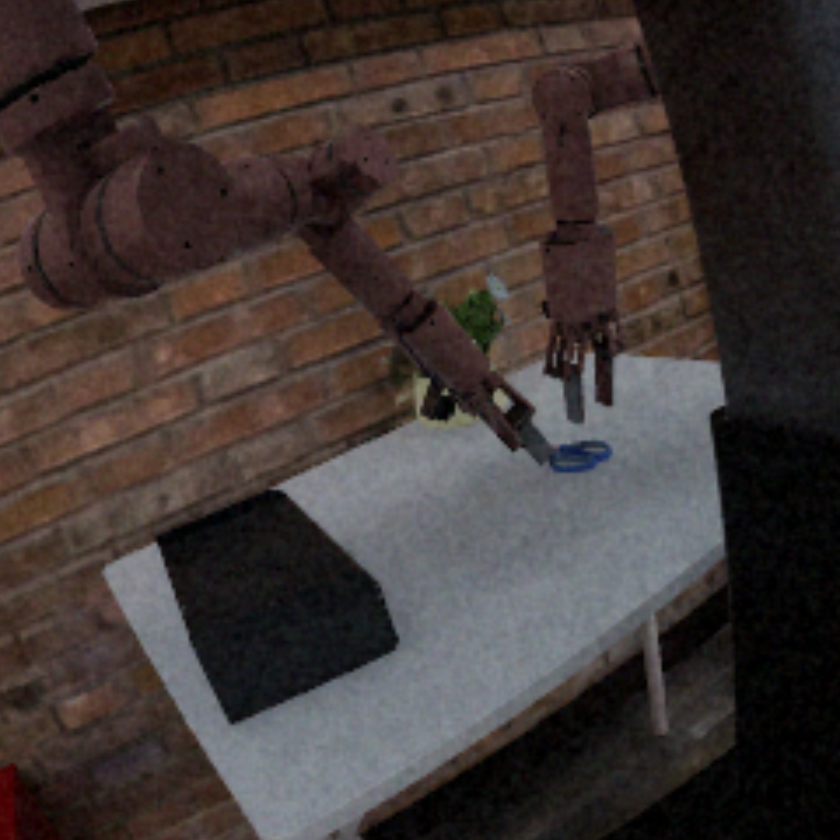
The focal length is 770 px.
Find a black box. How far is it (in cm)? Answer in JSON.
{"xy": [239, 607], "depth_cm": 58.8}
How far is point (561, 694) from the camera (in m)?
1.383
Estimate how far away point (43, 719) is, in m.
0.997
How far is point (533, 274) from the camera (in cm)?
121.2
